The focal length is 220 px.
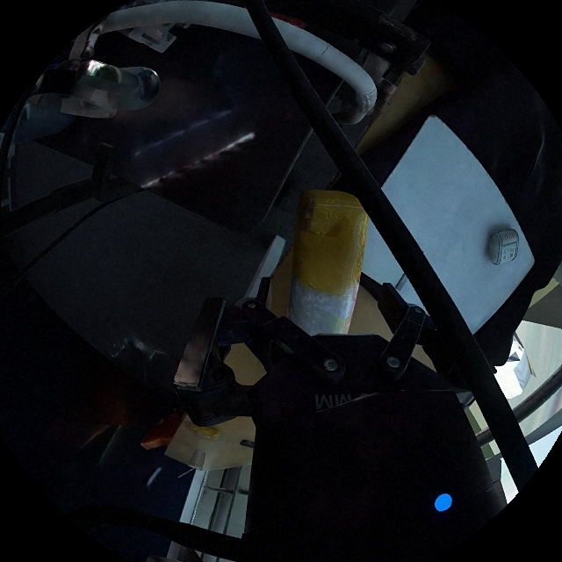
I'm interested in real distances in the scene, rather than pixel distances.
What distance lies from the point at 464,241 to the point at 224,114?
0.931 ft

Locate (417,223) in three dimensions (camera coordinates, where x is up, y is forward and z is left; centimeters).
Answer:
(6.3, 20.4, -15.0)

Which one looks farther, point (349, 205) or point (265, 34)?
point (349, 205)

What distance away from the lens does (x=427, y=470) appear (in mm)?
22

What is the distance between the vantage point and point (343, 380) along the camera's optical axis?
0.243ft

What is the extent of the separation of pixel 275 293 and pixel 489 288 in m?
0.330

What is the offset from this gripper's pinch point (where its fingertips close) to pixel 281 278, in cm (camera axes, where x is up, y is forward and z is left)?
(0.5, 12.1, 3.5)

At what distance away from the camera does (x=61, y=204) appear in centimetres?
9.9

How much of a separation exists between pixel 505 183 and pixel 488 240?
8.2 centimetres

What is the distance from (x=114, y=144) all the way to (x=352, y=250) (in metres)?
0.228

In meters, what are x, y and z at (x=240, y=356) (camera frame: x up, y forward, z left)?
(-0.143, 0.392, 0.077)

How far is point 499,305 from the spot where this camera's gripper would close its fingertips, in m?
0.330

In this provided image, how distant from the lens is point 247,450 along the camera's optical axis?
30.03 inches

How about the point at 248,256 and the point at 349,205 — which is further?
the point at 248,256

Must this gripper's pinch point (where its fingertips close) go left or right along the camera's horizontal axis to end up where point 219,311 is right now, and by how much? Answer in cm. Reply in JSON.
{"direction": "left", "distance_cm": 6.6}

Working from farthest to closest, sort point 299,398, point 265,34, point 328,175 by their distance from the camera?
point 328,175 > point 299,398 > point 265,34

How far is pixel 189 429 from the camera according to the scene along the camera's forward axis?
73.3cm

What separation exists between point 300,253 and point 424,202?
0.150 meters

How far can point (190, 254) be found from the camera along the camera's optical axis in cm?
110.3

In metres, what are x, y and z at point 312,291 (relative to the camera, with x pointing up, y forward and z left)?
(-0.010, 0.199, -0.028)

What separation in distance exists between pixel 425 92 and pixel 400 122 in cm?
5.8

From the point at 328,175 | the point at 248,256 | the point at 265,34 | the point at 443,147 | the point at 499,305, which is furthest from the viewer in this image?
the point at 248,256

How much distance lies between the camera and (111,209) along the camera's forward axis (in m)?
1.017

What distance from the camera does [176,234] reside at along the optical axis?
1.053m

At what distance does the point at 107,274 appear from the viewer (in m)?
1.287

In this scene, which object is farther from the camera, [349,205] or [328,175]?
[328,175]

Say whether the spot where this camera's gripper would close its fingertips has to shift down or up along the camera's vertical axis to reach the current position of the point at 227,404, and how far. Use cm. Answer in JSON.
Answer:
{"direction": "down", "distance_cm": 4.3}
